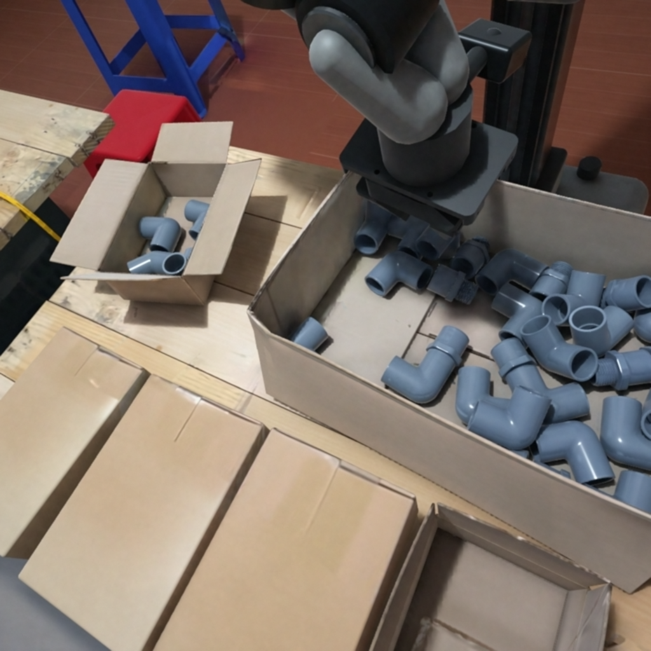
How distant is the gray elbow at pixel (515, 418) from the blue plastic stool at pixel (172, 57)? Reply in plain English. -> Somewhere around 155.2 centimeters.
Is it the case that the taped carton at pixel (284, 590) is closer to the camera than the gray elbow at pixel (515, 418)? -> yes
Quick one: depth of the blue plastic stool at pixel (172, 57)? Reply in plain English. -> Depth: 148.5 centimeters.
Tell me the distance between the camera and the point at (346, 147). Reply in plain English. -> Depth: 34.1 centimeters.
